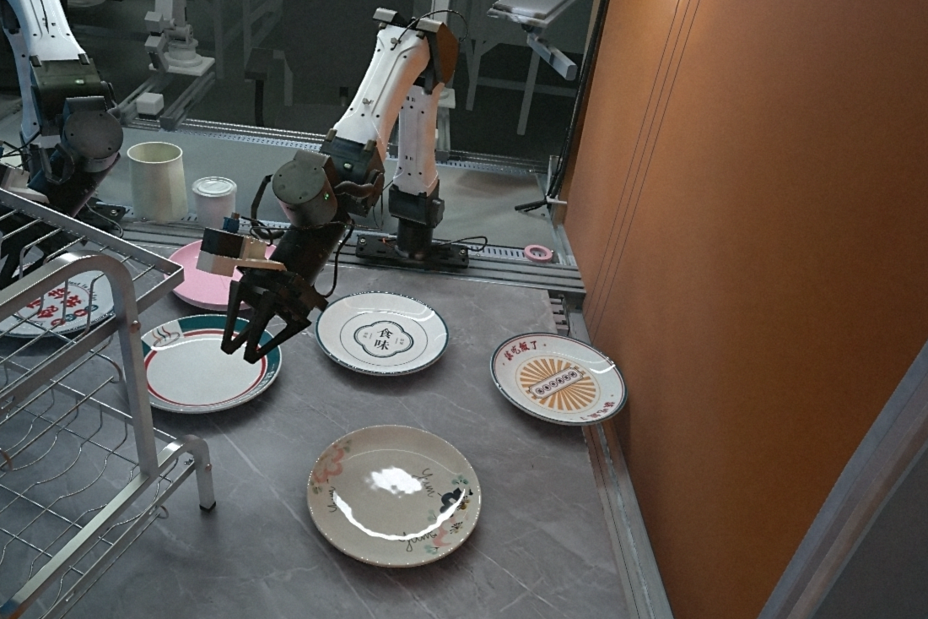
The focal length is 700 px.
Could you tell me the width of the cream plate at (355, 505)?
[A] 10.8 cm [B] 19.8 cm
B
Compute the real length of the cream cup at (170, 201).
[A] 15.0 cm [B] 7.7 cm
A
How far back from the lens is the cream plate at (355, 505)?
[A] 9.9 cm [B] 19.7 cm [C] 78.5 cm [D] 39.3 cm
C
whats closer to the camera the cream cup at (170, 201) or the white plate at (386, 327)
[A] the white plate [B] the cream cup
A
